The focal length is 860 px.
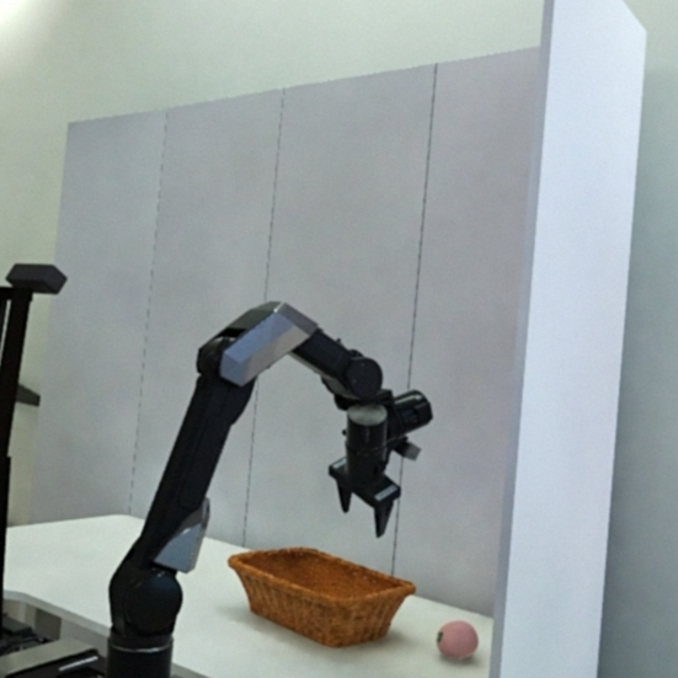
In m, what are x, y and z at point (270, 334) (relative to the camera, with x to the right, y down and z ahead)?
(-0.087, -0.006, 1.089)

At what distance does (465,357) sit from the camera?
1632 mm

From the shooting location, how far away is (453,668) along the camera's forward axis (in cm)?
128.5

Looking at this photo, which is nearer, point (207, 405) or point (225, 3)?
point (207, 405)

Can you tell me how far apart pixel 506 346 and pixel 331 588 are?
53.6cm

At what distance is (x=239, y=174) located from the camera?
2.03 meters

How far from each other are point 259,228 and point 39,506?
106.2 cm

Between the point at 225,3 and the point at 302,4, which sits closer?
the point at 302,4

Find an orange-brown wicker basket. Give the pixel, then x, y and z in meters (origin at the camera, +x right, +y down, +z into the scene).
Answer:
(309, 586), at (-0.053, 0.445, 1.554)

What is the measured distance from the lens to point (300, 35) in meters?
2.08

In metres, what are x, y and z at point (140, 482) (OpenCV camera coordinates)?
(-0.500, 0.363, 2.171)

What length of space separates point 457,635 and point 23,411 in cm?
177.1

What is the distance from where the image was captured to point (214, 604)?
1.49 metres

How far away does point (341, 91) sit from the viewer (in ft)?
6.09

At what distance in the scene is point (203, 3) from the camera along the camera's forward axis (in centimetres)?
229.2

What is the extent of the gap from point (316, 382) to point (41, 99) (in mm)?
1509

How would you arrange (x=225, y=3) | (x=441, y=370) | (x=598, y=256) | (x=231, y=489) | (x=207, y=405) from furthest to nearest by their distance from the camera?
(x=225, y=3) → (x=231, y=489) → (x=441, y=370) → (x=598, y=256) → (x=207, y=405)

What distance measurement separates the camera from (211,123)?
2105 mm

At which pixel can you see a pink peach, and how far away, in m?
[462,638], 1.308 m
